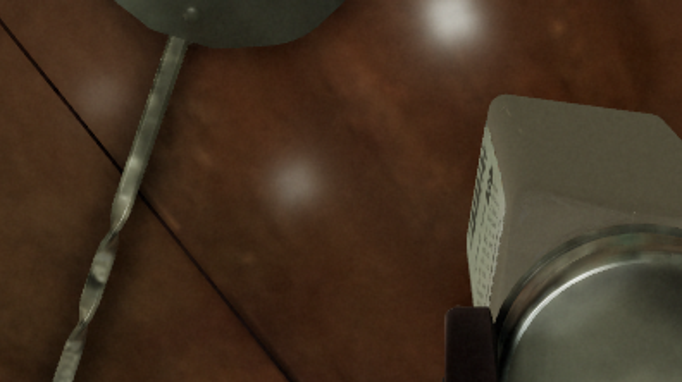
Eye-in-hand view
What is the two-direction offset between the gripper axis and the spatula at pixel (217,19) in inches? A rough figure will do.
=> 3 inches left, 1 inch up
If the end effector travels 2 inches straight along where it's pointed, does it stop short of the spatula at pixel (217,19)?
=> yes
